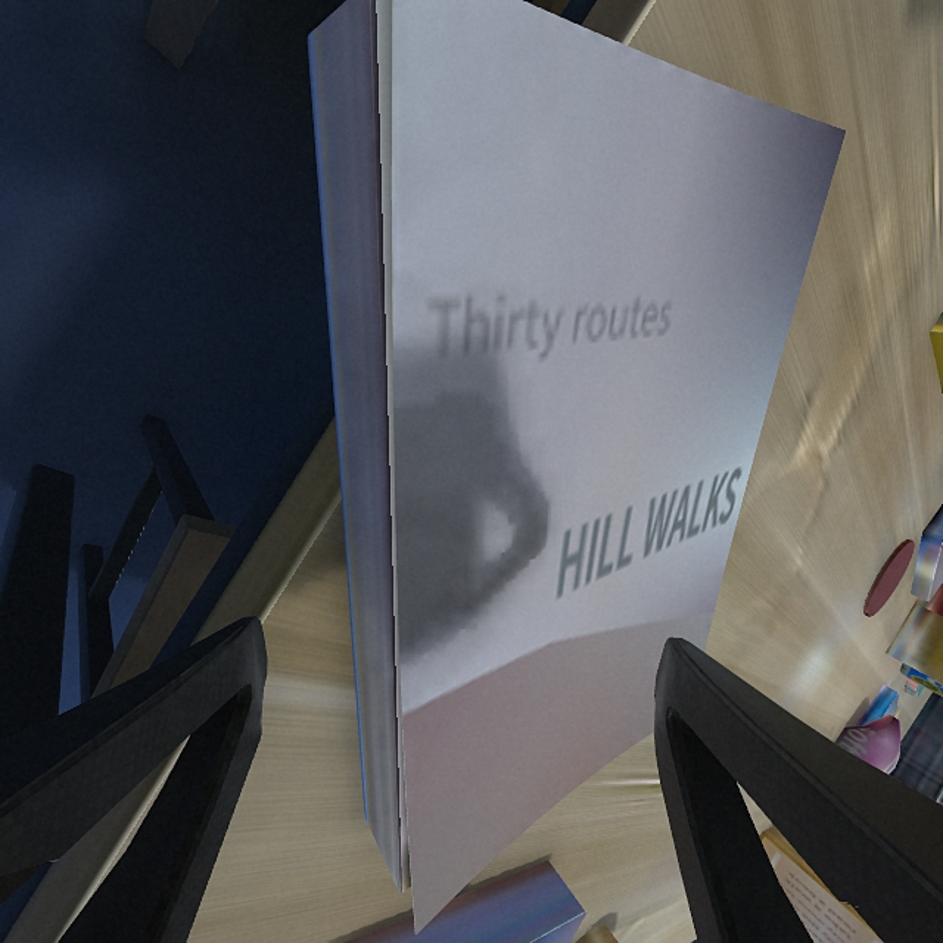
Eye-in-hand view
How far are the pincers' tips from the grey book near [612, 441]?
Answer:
About 69 mm
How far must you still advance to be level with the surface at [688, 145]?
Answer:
About 57 mm
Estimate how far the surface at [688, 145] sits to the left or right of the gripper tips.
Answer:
49 mm to the right
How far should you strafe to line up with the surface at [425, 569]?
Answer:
8 mm to the left
